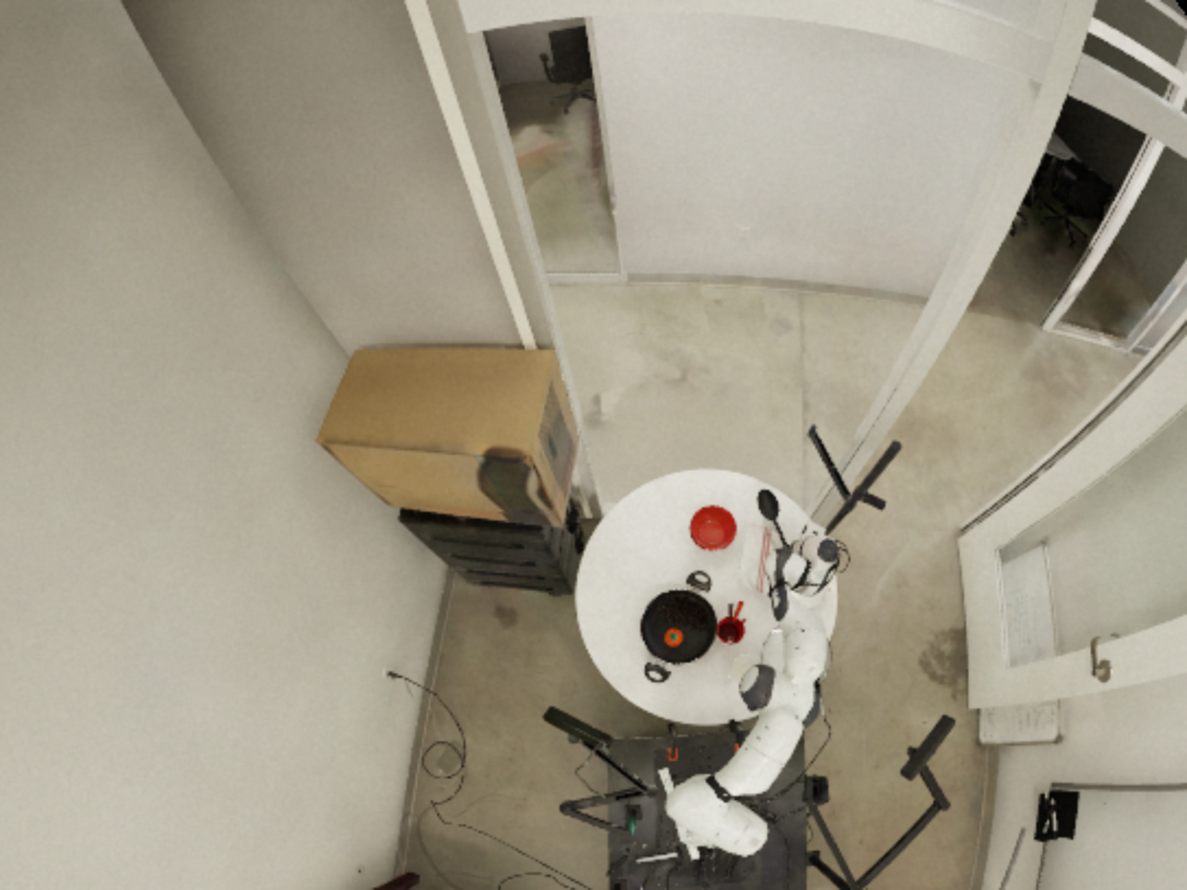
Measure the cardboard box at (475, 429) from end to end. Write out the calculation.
Actual span ~ 77.5 cm
Endpoints: (327, 412), (579, 442)
Span in the image = sqrt((579 - 327)**2 + (442 - 412)**2) = 254 px
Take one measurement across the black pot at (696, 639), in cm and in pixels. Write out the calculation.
Actual span ~ 25.1 cm
Endpoints: (640, 630), (716, 622)
Span in the image = sqrt((716 - 640)**2 + (630 - 622)**2) = 76 px
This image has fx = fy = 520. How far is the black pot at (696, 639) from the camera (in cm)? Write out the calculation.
Distance from the camera = focal length * actual span / span in the image = 520 * 25.1 / 76 = 171.7 cm
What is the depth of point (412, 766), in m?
2.06
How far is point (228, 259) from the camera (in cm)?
101.0
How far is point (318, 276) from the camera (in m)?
1.25
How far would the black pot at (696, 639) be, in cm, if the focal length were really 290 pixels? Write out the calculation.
Distance from the camera = focal length * actual span / span in the image = 290 * 25.1 / 76 = 95.8 cm
